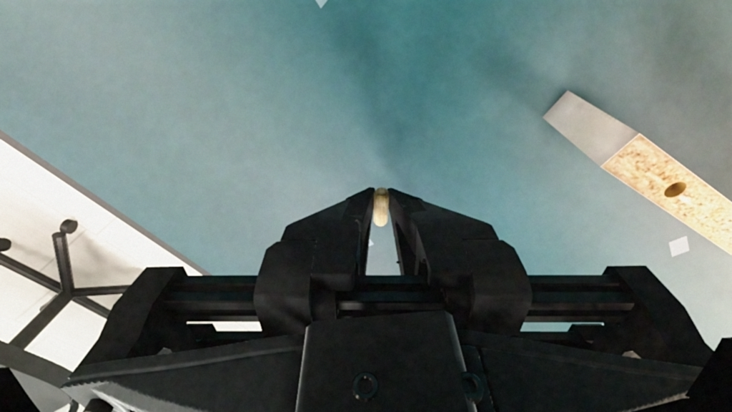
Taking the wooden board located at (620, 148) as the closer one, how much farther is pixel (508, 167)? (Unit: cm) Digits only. 6.6
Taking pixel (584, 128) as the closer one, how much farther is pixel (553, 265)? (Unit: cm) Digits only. 9.4
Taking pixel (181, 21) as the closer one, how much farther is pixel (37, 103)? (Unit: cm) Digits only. 2.6
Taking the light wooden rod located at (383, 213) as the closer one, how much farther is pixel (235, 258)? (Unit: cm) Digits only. 7.0
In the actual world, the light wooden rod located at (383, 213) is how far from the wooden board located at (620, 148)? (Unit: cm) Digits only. 10.5
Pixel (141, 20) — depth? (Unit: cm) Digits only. 14.5
